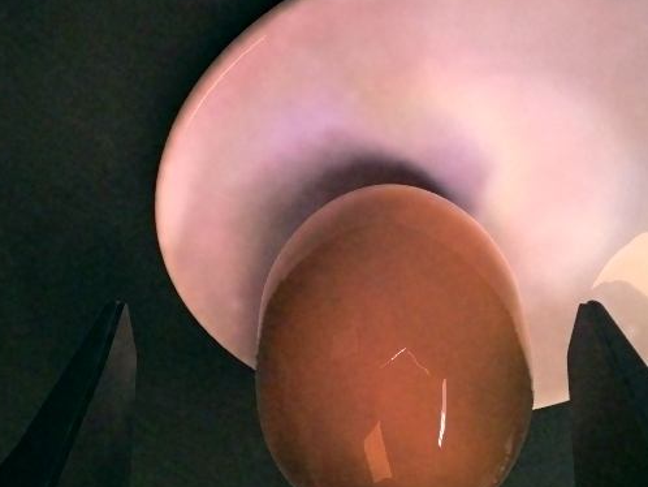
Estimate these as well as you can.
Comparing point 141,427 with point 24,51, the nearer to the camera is point 24,51.
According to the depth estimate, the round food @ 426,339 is 0.100 meters from the camera.
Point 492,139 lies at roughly 0.122 meters from the camera.
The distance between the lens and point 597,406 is 0.107 meters.
